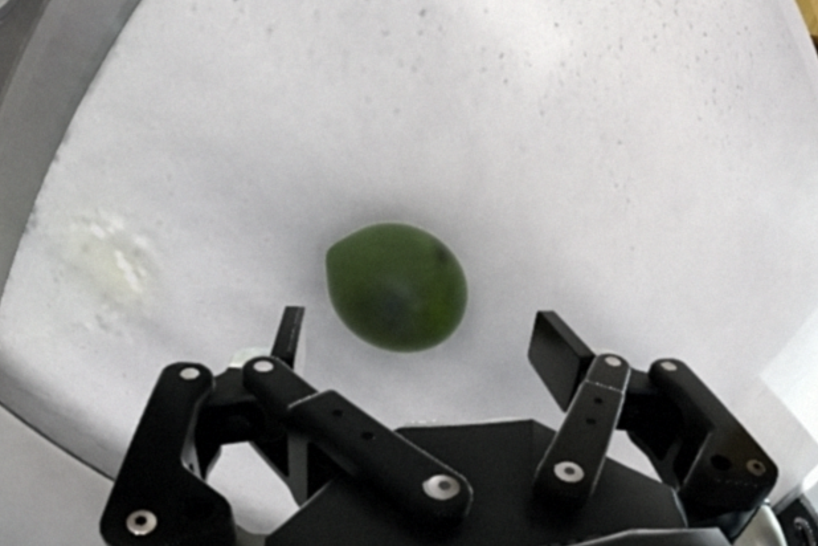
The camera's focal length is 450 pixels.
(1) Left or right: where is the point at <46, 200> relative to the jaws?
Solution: left
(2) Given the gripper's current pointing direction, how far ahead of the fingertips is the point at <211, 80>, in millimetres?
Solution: roughly 48 millimetres
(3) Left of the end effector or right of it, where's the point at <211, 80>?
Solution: left
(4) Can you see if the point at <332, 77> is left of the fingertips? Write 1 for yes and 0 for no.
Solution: 1
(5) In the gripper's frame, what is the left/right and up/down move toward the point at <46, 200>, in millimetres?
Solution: left by 197 millimetres, up by 36 millimetres
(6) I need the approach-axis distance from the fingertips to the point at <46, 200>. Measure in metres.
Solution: roughly 0.056 metres
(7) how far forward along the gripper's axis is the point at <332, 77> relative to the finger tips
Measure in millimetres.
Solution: roughly 48 millimetres
